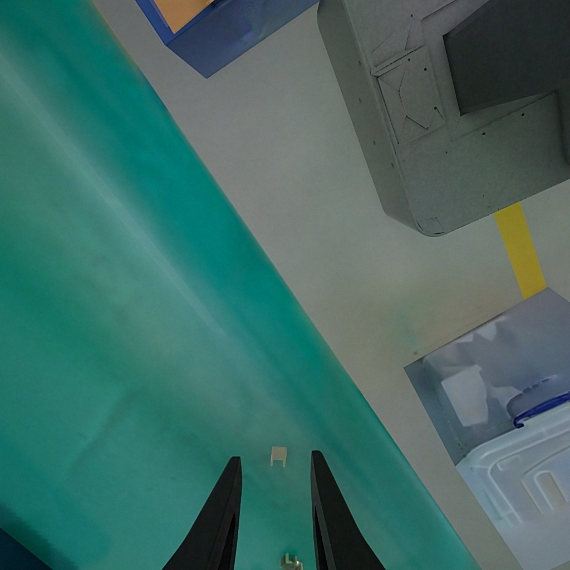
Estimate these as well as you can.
Operator: How far are point (x=265, y=21) and point (x=418, y=74) from each other in centimeters?
Robot: about 32.4 cm
Operator: How far are point (x=233, y=532) and point (x=413, y=131) from each other in centimeters?
Robot: about 58.9 cm
Operator: How far are point (x=509, y=477) and point (x=373, y=96) from each other in centimeters?
Robot: about 87.5 cm
Operator: What's nearer the camera in this picture, point (x=233, y=532) or point (x=418, y=74)?
Robot: point (x=233, y=532)
Operator: Is it the case that point (x=373, y=96) is closer to the camera than point (x=265, y=21)?
Robot: yes
